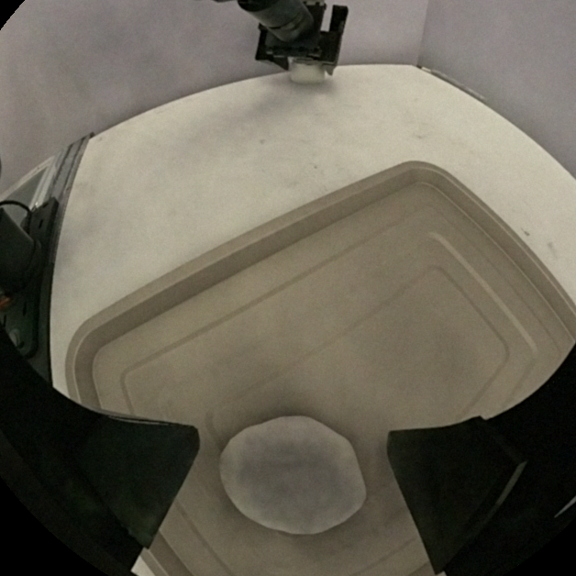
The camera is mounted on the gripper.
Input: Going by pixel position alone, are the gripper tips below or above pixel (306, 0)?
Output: Below
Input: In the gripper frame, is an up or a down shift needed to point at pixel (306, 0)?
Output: Up
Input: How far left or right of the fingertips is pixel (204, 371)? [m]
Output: 0.050 m to the left
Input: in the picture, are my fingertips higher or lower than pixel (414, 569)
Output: Higher
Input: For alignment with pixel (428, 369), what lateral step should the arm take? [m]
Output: 0.077 m to the right
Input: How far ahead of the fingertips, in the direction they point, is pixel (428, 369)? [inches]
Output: Approx. 1.6 in
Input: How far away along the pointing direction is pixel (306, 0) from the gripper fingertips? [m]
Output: Approx. 0.183 m
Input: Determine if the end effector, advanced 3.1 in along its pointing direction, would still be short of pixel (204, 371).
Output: No
